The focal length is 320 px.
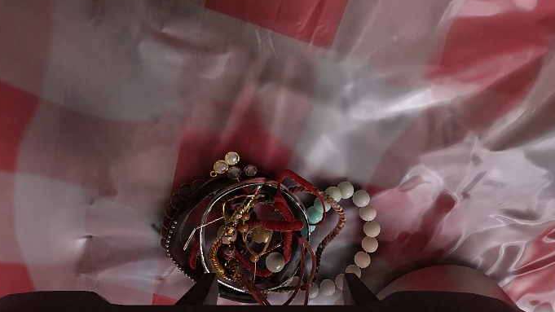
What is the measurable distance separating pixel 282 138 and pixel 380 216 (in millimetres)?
75

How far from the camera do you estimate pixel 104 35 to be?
0.147 metres

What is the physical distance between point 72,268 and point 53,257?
0.49 inches

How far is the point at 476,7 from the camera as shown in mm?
144

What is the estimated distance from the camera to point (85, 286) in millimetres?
199

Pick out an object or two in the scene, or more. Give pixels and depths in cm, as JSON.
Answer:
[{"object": "beaded bracelet", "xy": [364, 212], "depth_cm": 17.1}, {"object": "silver bangle", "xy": [223, 192], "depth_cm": 15.2}, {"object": "black studded bracelet", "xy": [182, 259], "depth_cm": 17.4}]

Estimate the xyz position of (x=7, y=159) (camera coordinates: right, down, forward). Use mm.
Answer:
(-138, 2, 168)

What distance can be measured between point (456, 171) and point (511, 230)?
0.060 metres

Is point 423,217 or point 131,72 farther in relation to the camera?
point 423,217

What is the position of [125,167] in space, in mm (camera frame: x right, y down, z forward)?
(-79, 6, 169)

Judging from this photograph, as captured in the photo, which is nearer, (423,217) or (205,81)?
(205,81)

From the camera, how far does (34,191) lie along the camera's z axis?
174 mm

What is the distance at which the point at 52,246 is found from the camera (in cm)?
18.6

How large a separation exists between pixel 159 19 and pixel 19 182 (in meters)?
0.115

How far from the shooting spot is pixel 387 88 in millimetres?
155

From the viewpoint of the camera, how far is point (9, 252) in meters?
0.187

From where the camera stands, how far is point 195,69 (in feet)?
0.504
